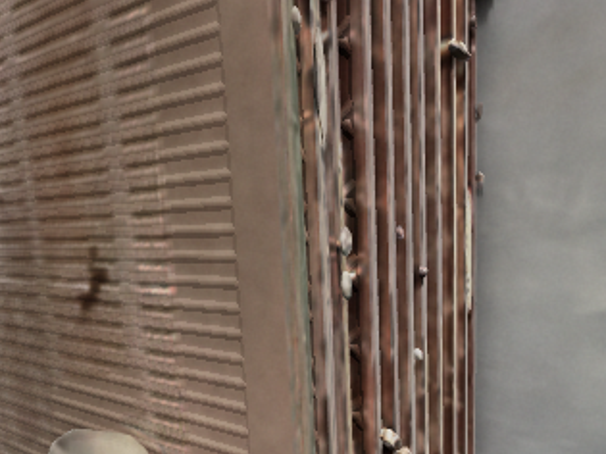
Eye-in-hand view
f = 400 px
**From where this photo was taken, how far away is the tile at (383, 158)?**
0.120 meters

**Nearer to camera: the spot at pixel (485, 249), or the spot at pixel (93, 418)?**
the spot at pixel (93, 418)

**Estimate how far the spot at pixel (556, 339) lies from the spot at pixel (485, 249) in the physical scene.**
0.038 meters

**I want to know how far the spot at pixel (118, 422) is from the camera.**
0.125 meters

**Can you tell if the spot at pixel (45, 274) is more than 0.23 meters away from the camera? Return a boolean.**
false

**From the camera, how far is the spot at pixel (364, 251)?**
0.116 meters

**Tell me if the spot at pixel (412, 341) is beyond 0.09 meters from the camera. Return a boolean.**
true

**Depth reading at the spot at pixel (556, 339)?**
0.155 meters

